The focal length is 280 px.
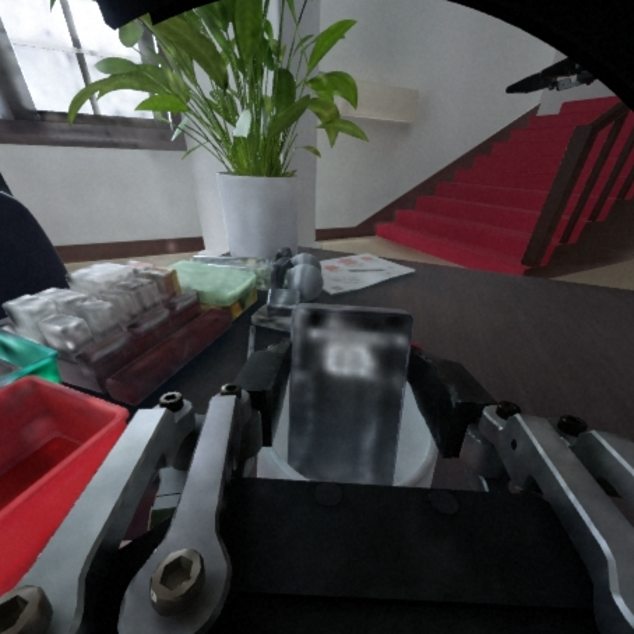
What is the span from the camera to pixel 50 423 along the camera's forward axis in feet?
0.693

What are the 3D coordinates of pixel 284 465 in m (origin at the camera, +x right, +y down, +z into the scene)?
(-0.012, 0.058, 0.108)

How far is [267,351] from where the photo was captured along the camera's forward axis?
107 millimetres

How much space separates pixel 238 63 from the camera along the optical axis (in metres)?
0.456

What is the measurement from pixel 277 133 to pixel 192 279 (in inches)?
12.65

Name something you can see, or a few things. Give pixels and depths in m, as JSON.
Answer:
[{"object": "long dark red block", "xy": [182, 349], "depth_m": 0.286}, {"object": "printed paper leaflet", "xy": [345, 279], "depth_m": 0.511}, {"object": "gray cordless microphone", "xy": [268, 281], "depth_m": 0.424}, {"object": "potted plant", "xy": [270, 205], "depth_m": 0.522}]

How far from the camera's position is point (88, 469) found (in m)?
0.159

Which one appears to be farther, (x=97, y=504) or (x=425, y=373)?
(x=425, y=373)

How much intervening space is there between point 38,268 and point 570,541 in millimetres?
822

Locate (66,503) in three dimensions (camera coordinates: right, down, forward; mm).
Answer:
(-135, 101, 150)

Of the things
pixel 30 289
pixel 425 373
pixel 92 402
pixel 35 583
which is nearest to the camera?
pixel 35 583

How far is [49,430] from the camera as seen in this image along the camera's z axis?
21.2 cm

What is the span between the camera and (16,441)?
194 millimetres

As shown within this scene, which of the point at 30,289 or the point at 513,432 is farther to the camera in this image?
the point at 30,289

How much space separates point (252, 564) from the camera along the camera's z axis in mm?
35

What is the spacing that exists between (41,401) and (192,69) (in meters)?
0.587

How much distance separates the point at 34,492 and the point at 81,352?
0.141m

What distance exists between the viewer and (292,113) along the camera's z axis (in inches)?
18.72
